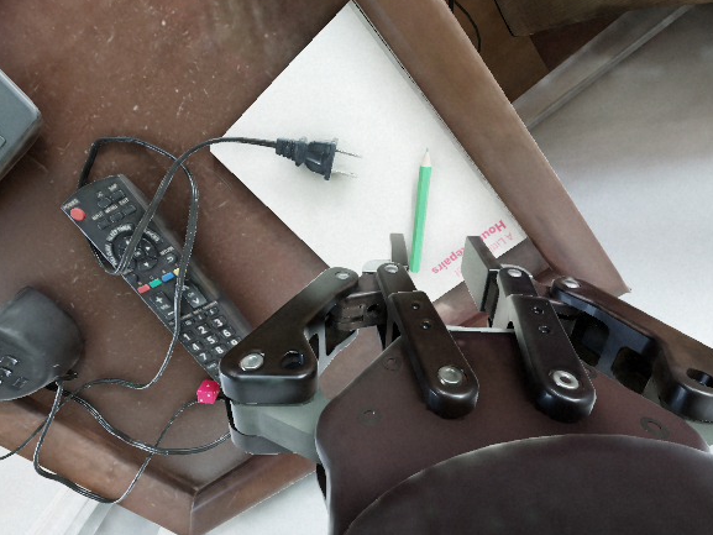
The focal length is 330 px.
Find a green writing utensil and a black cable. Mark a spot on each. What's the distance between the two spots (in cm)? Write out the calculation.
Green writing utensil: at (415, 268), depth: about 23.9 cm
Black cable: at (325, 150), depth: about 19.8 cm
Offset in the image plane: about 9.5 cm
Depth offset = 23.9 - 19.8 = 4.1 cm
Total distance = sqrt(offset in the image plane^2 + depth offset^2) = sqrt(9.5^2 + 4.1^2) = 10.3 cm
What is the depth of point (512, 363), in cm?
8.7
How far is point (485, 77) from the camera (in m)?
0.176
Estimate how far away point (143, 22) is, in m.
0.192
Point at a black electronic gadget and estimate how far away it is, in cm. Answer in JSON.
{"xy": [16, 360], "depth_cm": 24.5}
